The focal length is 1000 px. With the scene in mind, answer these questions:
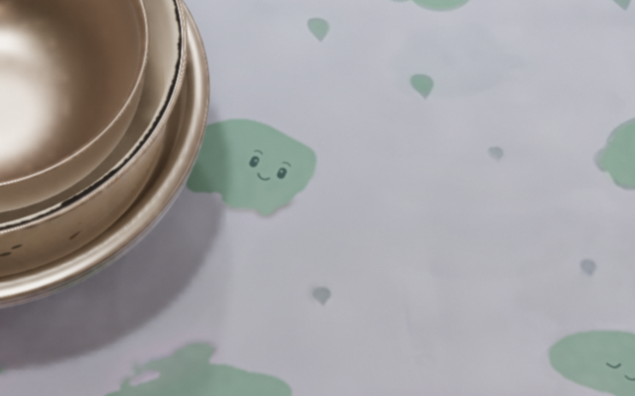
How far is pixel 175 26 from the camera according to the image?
37.6cm

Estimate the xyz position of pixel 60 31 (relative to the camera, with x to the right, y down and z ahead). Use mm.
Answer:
(-111, -72, 429)

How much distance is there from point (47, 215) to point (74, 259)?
0.105 feet

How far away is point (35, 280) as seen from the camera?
0.36 m

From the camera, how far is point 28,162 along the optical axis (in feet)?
1.33

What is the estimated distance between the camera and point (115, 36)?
417 mm

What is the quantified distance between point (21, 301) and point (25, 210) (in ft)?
0.18

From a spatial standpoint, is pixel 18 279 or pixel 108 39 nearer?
pixel 18 279

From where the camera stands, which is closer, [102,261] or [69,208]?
[69,208]

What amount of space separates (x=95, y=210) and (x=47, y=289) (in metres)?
0.03

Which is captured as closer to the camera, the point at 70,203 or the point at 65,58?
the point at 70,203

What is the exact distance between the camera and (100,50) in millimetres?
423

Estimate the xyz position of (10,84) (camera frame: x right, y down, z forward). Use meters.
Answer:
(-0.130, -0.048, 0.424)

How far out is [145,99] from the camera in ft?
1.42

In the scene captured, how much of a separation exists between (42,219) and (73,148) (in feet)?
0.26

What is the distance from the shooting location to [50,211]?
0.34m

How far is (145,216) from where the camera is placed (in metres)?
0.37

